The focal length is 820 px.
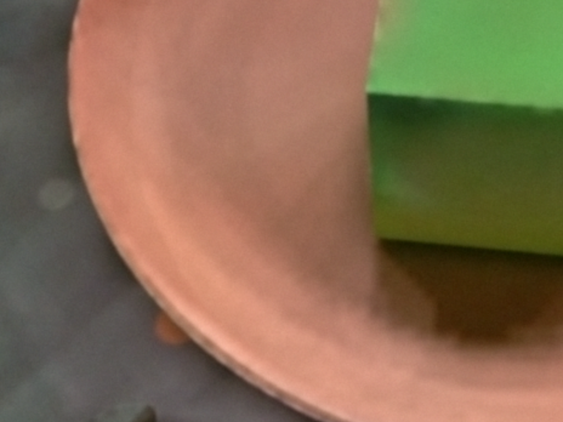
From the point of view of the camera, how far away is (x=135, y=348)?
17.7 cm

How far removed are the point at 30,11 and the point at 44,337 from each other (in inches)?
3.72

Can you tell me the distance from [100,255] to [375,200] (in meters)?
0.064

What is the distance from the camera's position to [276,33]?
215 millimetres

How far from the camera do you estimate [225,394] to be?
170mm

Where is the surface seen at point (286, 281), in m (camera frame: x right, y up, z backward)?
(0.001, -0.016, -0.178)

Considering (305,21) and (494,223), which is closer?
(494,223)

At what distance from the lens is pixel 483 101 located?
0.136m

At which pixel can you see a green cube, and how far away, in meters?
[549, 164], 0.147 meters

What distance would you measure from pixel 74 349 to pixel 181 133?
56 mm

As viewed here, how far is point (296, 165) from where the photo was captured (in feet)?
0.639

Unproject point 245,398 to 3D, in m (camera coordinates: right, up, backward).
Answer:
(-0.007, -0.039, -0.168)

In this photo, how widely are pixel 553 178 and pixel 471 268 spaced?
3.3cm

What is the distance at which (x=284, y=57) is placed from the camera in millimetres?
211

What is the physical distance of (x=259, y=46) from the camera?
21.4 centimetres

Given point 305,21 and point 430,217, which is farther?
point 305,21

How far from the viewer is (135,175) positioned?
185 mm
